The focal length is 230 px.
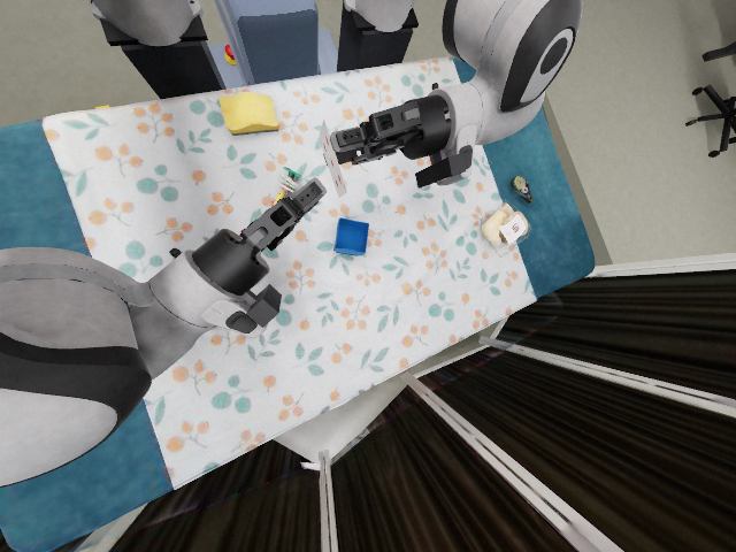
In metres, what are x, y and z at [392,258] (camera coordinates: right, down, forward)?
(0.057, -0.041, 0.523)

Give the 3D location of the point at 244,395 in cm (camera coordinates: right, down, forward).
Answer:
(-23.4, 22.6, 43.3)

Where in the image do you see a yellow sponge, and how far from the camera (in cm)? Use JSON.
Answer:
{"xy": [259, 110], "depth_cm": 45.5}

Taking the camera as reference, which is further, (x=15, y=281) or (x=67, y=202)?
(x=67, y=202)

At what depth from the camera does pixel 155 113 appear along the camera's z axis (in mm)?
439

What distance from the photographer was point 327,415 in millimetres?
1156

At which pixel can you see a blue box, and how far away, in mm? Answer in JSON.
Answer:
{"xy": [357, 239], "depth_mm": 487}

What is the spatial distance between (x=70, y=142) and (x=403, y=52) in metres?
0.771

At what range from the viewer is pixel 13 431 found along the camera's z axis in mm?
123

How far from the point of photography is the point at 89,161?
0.409 m

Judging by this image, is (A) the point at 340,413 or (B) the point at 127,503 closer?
(B) the point at 127,503

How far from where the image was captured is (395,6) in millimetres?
527

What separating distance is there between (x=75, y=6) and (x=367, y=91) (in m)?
1.660

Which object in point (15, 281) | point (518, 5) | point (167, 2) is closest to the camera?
point (15, 281)

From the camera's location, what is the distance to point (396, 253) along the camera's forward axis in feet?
1.724

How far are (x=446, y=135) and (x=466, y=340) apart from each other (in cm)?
129.1

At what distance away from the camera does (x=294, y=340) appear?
46.1 cm

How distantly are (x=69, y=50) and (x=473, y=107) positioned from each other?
1850 millimetres

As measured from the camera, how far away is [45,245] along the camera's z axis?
1.268 ft
